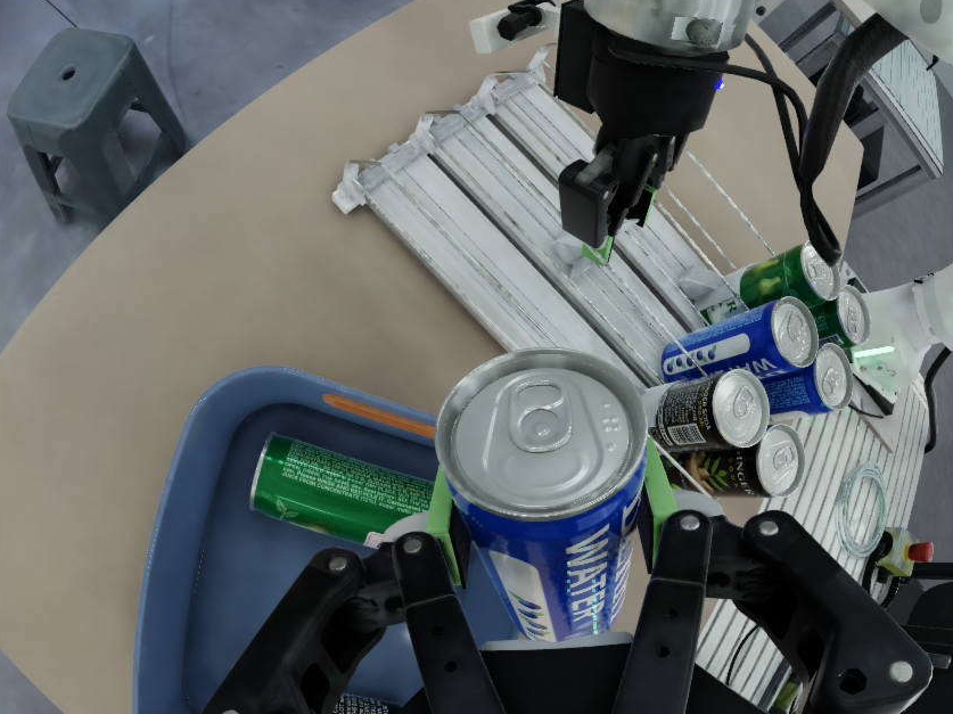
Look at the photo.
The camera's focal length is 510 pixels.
Measured from the fingertips in the gripper frame, the green can at (x=345, y=483) lies 11.5 centimeters left, 8.2 centimeters down and 8.8 centimeters forward.
Laterally, the black beverage can at (x=703, y=417) lies away from the gripper tips by 10.1 centimeters right.
The range from the camera to the black beverage can at (x=703, y=417) is 30.8 centimeters.
